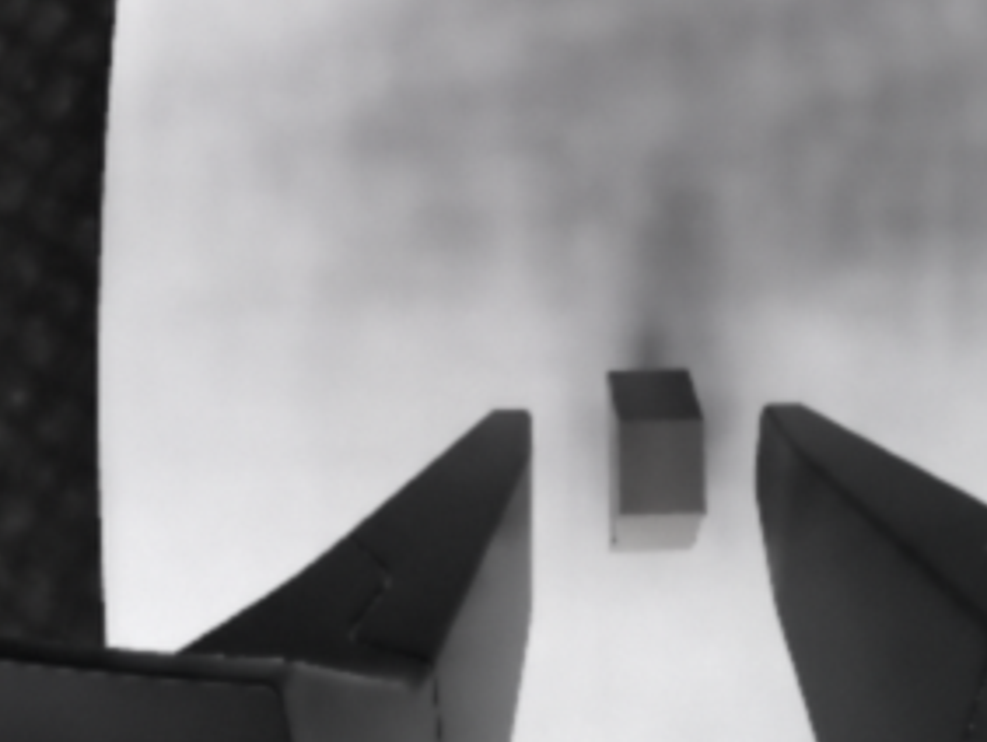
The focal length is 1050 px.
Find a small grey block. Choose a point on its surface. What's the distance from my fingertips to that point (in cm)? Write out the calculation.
Where the fingertips would meet: at (645, 455), depth ≈ 10.9 cm
Small grey block: at (670, 449), depth ≈ 10.6 cm
Ahead = object depth - fingertip depth = 10.6 - 10.9 = -0.3 cm
Right of the fingertips ≈ 0.2 cm
Down from the fingertips ≈ -0.1 cm
Distance = √(ahead² + right² + down²) = √((-0.3)² + 0.2² + (-0.1)²) = 0.4 cm
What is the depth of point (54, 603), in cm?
13.8
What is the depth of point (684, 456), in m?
0.106
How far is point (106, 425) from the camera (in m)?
0.135
